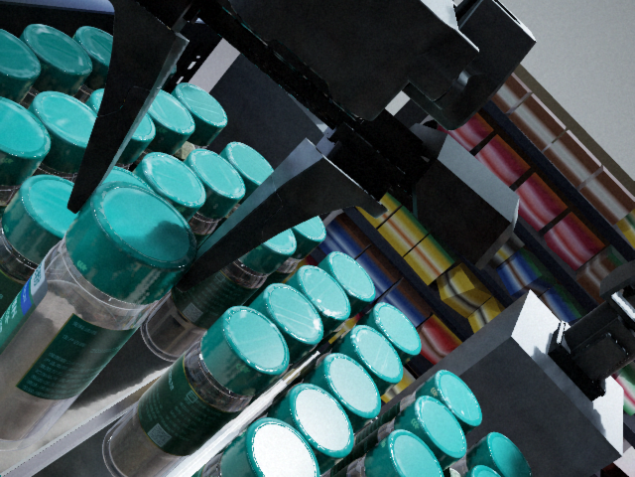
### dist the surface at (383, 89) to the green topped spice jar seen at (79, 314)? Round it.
About 0.13 m.

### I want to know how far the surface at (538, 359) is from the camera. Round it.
Maybe 0.66 m.

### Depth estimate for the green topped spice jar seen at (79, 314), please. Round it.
Approximately 0.25 m.

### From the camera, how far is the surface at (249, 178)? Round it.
I'd estimate 0.46 m.

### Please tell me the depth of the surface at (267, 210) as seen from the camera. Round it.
0.25 m.

